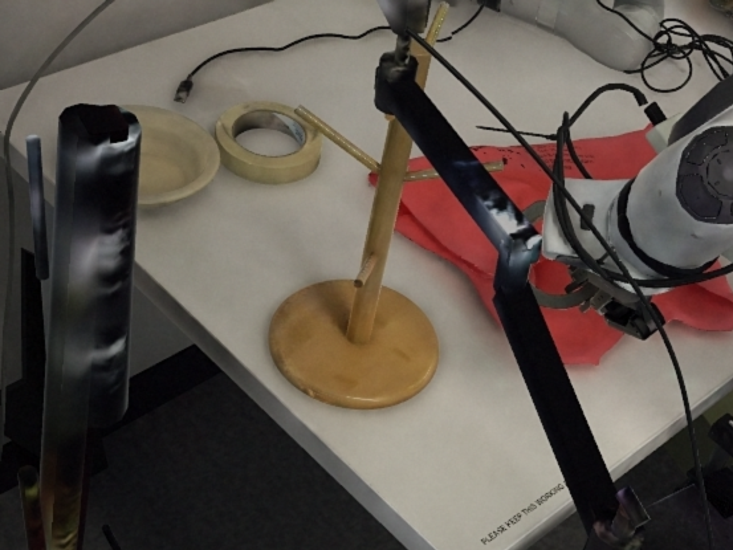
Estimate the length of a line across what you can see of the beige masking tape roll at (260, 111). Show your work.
Physical size ≈ 11.5 cm
Edges: (214, 135), (321, 150)
Size in the image = sqrt((321 - 214)^2 + (150 - 135)^2) = 108 px
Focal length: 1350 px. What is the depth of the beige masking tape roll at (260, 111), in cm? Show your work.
Distance from the camera = focal length * physical size / size in the image = 1350 * 11.5 / 108 = 143.8 cm
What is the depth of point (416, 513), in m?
1.181
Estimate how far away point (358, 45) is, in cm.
166.5
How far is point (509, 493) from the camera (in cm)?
122.0
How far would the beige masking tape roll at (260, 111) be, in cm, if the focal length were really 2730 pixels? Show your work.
Distance from the camera = focal length * physical size / size in the image = 2730 * 11.5 / 108 = 290.7 cm
